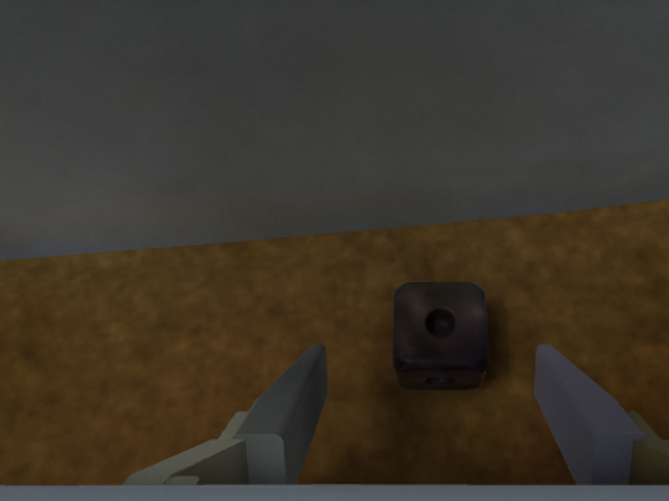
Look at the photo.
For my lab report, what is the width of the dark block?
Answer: Around 0.035 m.
